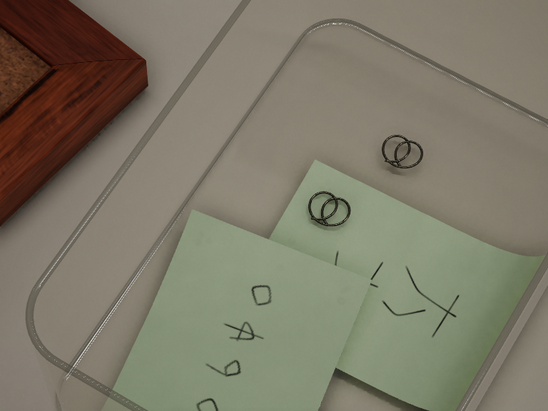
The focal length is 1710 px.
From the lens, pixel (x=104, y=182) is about 47.0 cm away.
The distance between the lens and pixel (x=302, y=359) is 44.2 cm.
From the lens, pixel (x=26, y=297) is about 45.4 cm away.
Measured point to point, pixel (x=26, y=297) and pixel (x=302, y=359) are 7.6 cm apart.
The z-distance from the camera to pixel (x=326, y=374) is 44.0 cm.
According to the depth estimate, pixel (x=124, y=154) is 47.4 cm from the camera.
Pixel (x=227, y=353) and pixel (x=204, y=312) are 1.3 cm apart.
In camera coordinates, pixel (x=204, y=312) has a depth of 44.8 cm.
